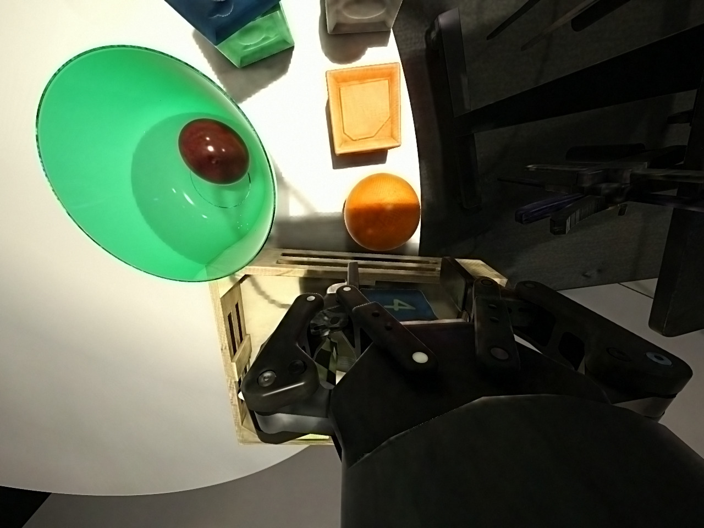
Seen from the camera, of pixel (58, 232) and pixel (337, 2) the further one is pixel (58, 232).
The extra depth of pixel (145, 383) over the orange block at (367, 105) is 17.2 centimetres.
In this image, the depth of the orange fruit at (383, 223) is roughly 19.4 centimetres.
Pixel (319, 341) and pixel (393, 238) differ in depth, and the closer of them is pixel (319, 341).
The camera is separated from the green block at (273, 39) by 18.9 centimetres.
